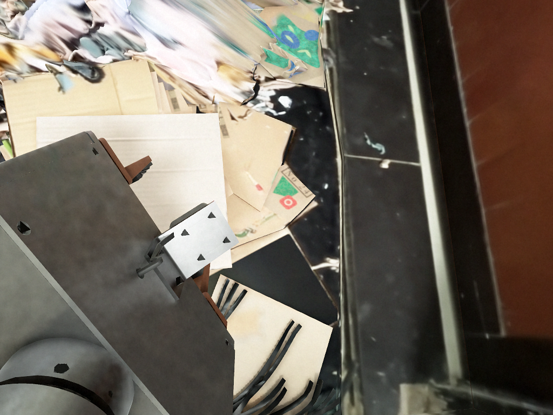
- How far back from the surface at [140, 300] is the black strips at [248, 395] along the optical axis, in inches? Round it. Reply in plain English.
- I'd say 15 in.
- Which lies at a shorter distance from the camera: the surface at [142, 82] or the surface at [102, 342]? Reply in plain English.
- It's the surface at [102, 342].
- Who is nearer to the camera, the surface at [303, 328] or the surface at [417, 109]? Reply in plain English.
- The surface at [303, 328] is the nearer one.
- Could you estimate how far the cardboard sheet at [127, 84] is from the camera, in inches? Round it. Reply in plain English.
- 20 in.
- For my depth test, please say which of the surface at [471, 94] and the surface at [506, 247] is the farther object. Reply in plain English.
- The surface at [471, 94].
